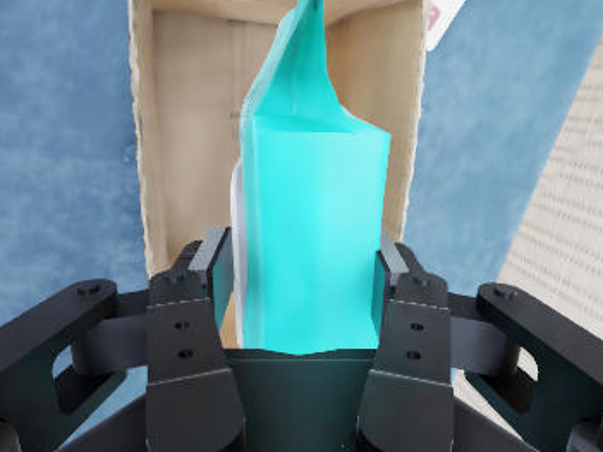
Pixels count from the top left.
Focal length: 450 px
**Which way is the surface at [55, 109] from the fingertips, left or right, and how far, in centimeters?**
left: 16.8

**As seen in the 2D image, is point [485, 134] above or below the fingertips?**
above

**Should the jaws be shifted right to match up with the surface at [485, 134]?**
yes

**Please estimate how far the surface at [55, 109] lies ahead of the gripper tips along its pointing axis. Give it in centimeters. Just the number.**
18.6

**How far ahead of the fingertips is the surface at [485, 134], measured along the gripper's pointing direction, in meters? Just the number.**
0.278

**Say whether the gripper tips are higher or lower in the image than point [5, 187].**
lower

